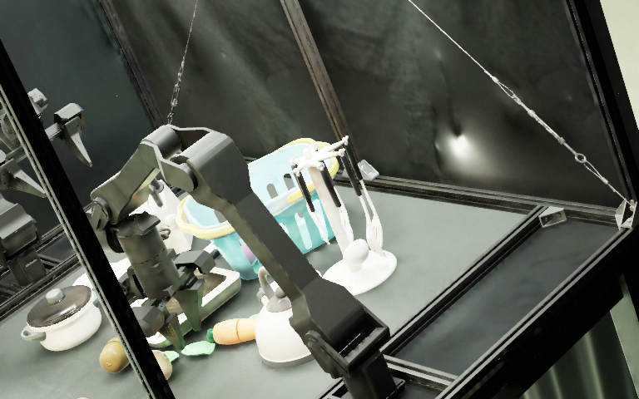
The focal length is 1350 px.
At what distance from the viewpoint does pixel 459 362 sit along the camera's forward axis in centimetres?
174.3

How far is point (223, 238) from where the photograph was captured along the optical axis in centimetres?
209.9

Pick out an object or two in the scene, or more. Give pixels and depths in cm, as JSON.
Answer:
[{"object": "toy carrot", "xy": [221, 336], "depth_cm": 198.3}, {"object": "white pot", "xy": [72, 325], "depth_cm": 216.0}, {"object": "husk leaf", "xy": [202, 348], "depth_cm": 201.6}, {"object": "dark pot lid", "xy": [43, 313], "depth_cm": 217.1}, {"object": "toy serving spoon", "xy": [373, 246], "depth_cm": 200.1}]

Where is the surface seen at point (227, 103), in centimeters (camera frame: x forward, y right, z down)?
(253.2, -17.3, -18.1)

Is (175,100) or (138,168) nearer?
(138,168)

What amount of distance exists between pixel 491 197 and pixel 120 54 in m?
0.963

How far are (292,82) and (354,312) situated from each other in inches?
28.77

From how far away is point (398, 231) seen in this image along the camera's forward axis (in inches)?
83.65

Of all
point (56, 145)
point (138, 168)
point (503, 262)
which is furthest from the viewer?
point (56, 145)

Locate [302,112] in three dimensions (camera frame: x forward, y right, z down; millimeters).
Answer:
(2361, -30, -153)

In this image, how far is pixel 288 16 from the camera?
2.191 meters

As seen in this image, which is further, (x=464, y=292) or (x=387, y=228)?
(x=387, y=228)

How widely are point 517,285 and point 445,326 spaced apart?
0.118 metres

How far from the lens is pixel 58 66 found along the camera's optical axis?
260.8 centimetres

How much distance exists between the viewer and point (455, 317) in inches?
72.53

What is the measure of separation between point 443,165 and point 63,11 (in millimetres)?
889

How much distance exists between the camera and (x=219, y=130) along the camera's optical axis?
8.569 ft

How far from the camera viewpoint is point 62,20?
102.67 inches
